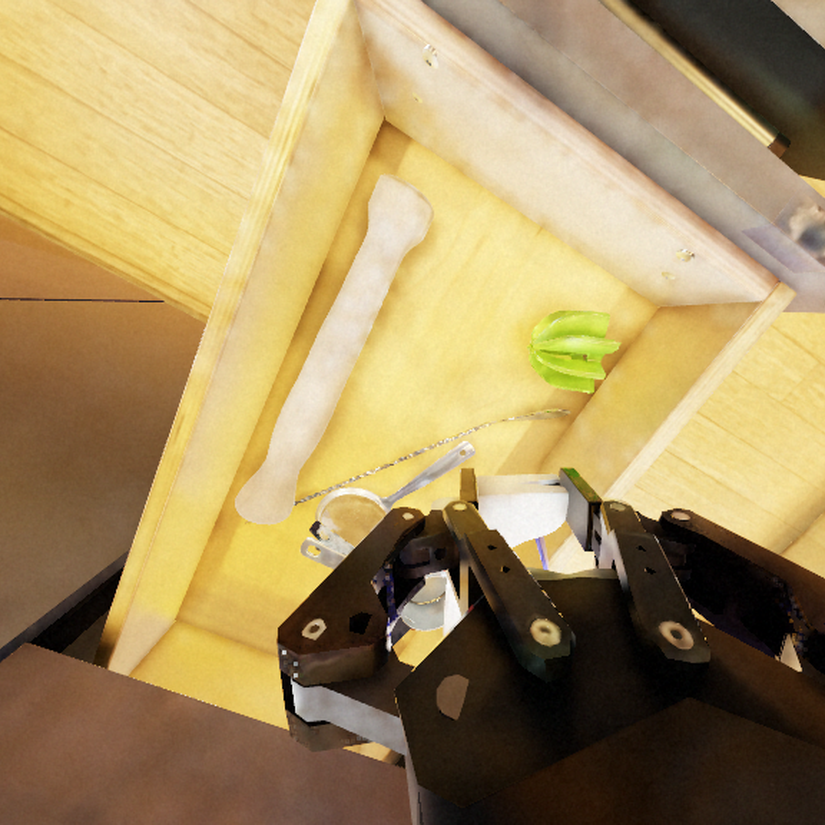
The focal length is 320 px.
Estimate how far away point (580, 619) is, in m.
0.074
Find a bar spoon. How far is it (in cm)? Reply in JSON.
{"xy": [530, 417], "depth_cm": 28.0}
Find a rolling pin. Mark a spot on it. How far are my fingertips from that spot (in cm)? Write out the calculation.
Where the fingertips would meet: pixel (516, 486), depth ~ 16.6 cm
Rolling pin: pixel (406, 228), depth ~ 20.5 cm
Forward = object depth - fingertip depth = 20.5 - 16.6 = 3.9 cm
Right of the fingertips ~ -6.0 cm
Down from the fingertips ~ -15.4 cm
Total distance = sqrt(forward**2 + right**2 + down**2) = sqrt(3.9**2 + (-6.0)**2 + (-15.4)**2) = 17.0 cm
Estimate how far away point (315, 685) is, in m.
0.066
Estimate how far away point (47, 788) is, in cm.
16.9
